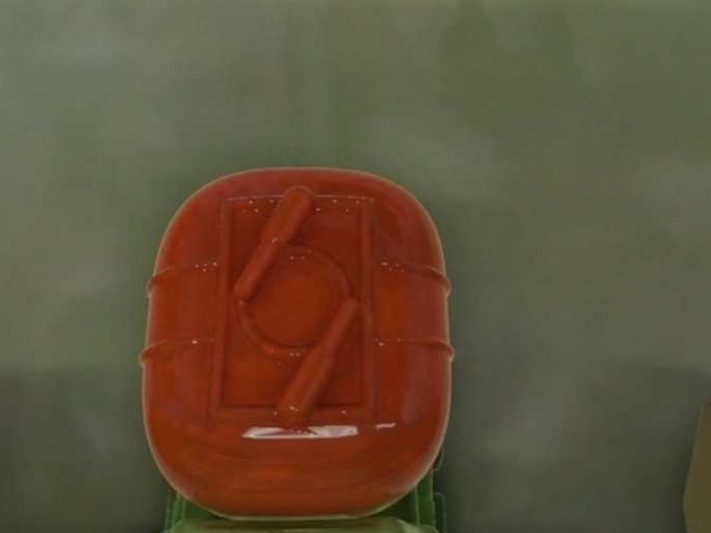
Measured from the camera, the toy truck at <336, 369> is 71 mm away.
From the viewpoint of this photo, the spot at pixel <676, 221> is 116 mm away.
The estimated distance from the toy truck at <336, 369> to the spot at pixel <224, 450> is 10 mm.
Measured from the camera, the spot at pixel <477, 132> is 122 mm away.
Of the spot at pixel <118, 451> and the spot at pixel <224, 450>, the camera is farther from the spot at pixel <118, 451>.
